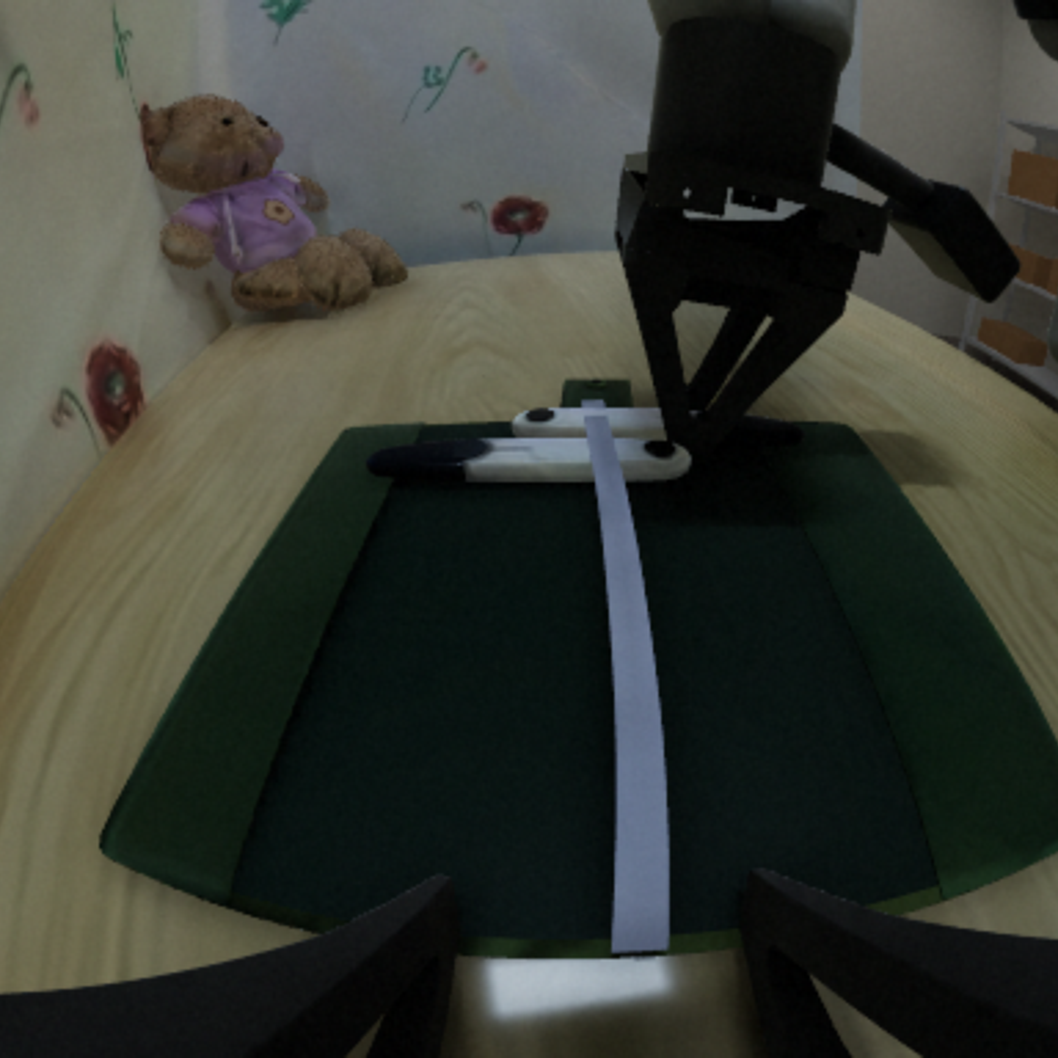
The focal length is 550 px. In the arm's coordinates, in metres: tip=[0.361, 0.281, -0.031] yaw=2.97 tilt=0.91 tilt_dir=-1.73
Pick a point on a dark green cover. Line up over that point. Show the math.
Dark green cover: at (511, 621)
Where the gripper would land: (600, 913)
Offset right in the picture: about -0.021 m
Offset up in the picture: about 0.072 m
Picture right, in the arm's axes = (cos(yaw), sin(yaw)) = (cos(2.97), sin(2.97)) = (-0.985, 0.171)
Picture up, in the arm's axes = (-sin(yaw), cos(yaw)) = (-0.171, -0.985)
Move = offset right * picture right + offset up * picture up = -0.021 * (-0.985, 0.171) + 0.072 * (-0.171, -0.985) = (0.008, -0.075) m
New position = tip + move = (0.361, 0.281) + (0.008, -0.075) = (0.369, 0.206) m
Distance to move = sqrt(0.008^2 + (-0.075)^2) = 0.075 m
Lined up already (within 0.02 m)? 0.075 >= 0.02, so no
